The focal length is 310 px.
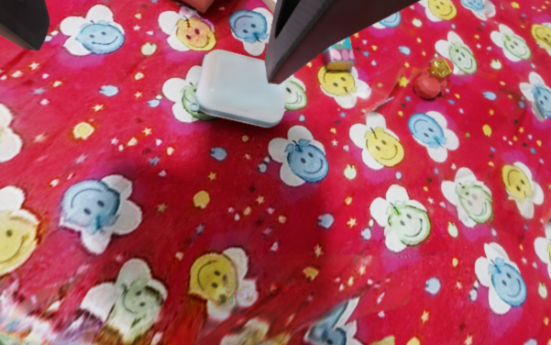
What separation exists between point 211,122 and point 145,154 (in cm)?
4.4

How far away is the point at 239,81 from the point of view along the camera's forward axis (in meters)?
0.183

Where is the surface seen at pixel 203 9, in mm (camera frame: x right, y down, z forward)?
(-53, -114, 216)

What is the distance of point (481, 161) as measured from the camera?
24.8 cm

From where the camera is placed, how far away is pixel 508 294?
0.706ft

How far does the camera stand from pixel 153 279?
156 millimetres

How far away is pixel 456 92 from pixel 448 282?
151 mm

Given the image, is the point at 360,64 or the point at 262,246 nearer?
the point at 262,246

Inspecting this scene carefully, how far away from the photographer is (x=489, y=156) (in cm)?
25.2

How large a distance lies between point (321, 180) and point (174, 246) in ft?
0.318

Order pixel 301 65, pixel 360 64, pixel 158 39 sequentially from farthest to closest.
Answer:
pixel 360 64 → pixel 158 39 → pixel 301 65

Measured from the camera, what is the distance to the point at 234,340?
0.579 ft

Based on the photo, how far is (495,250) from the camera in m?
0.226

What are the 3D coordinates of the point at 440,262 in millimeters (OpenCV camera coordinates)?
(98, 56, 203)

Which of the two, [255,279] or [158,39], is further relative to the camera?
[158,39]

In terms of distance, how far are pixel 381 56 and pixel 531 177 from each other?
0.471 feet

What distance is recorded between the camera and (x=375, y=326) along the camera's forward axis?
0.630ft

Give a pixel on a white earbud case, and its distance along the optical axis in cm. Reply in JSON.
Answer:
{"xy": [245, 94], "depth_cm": 18.1}
